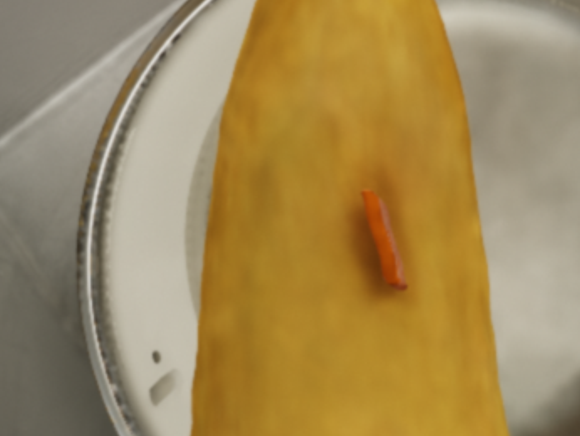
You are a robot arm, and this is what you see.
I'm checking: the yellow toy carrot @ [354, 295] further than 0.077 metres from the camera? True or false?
True.
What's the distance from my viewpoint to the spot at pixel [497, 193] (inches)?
9.5
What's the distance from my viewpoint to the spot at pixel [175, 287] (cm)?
23.5
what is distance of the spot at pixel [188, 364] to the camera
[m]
0.231
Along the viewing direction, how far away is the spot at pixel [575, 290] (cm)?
23.9
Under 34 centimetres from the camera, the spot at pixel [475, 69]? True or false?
True.
